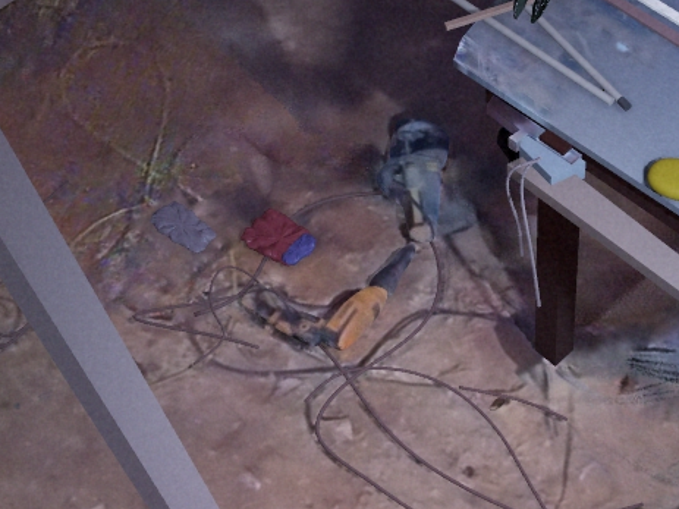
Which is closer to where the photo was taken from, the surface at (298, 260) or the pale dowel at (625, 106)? The closer one is the pale dowel at (625, 106).
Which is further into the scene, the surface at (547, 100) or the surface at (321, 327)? It would be the surface at (321, 327).
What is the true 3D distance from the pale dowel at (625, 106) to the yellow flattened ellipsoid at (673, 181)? Best guess: 0.20 meters.
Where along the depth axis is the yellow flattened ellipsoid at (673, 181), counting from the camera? I'd estimate 2.93 meters.
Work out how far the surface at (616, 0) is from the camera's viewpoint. Approximately 3.23 meters.
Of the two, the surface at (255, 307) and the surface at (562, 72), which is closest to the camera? It's the surface at (562, 72).
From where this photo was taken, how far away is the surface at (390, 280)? Looks like 3.76 meters.
